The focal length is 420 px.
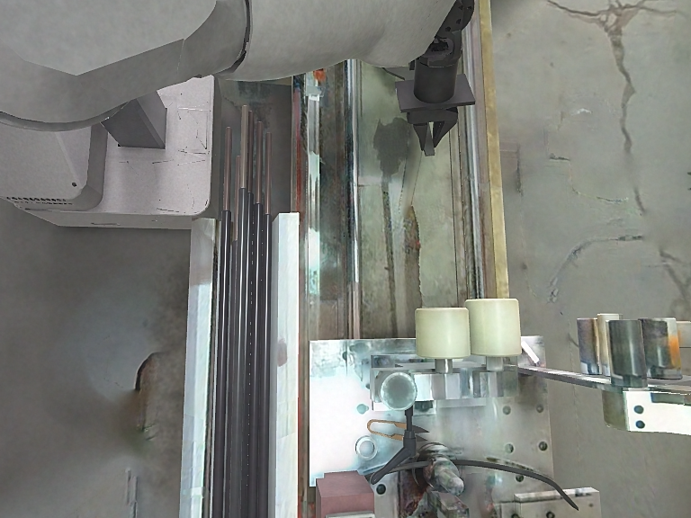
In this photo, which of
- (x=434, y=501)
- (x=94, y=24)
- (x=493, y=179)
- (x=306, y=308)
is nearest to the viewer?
(x=94, y=24)

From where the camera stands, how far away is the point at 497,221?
815mm

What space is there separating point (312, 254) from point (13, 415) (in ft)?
3.711

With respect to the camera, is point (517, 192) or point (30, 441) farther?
point (517, 192)

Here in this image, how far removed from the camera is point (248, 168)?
65.9 cm

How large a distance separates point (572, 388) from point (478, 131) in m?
1.162

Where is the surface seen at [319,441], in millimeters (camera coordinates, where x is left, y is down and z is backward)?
(38, 273, -628)

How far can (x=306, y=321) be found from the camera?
0.750m

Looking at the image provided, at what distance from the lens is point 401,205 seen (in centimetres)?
80.1

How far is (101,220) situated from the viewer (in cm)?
120.1

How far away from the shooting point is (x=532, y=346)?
680 millimetres

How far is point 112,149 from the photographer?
1144 mm

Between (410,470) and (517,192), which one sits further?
(517,192)

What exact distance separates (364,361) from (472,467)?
0.241 m

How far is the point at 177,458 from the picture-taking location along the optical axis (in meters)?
1.284

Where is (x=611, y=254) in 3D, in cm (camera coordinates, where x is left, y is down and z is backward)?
(-105.3, -2.0, -165.7)

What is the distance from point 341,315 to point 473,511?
14.62 inches
